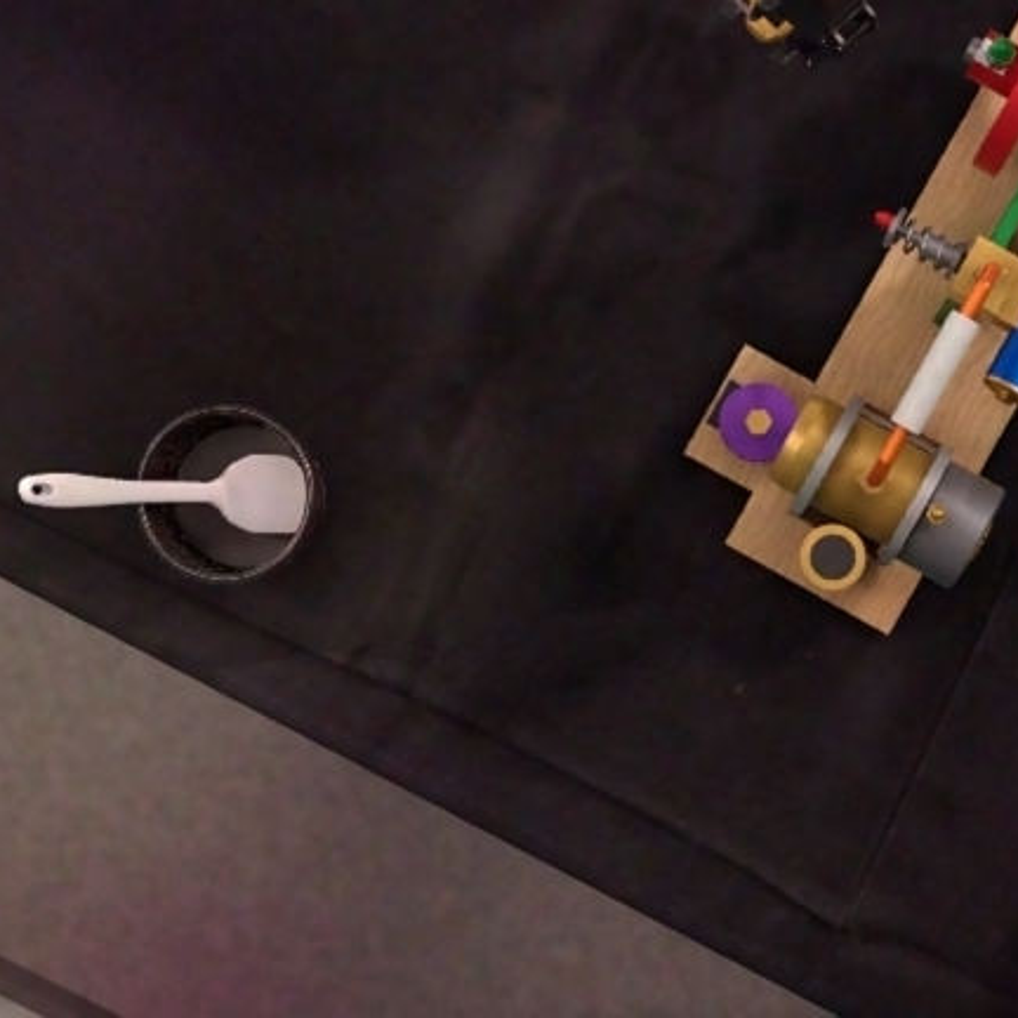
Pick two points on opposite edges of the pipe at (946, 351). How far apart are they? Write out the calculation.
Real span ≈ 13.0 cm
Edges: (866, 494), (998, 259)
Span in the image = √((998 - 866)² + (494 - 259)²) = 270 px
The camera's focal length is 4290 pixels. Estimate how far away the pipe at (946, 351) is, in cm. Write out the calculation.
Depth = focal length · real span / span in the image = 4290 · 13.0 / 270 = 206.6 cm
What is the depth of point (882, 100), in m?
2.22
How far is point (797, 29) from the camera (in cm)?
211.7
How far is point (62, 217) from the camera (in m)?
2.20
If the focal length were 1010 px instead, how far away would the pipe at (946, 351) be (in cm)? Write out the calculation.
Depth = focal length · real span / span in the image = 1010 · 13.0 / 270 = 48.6 cm
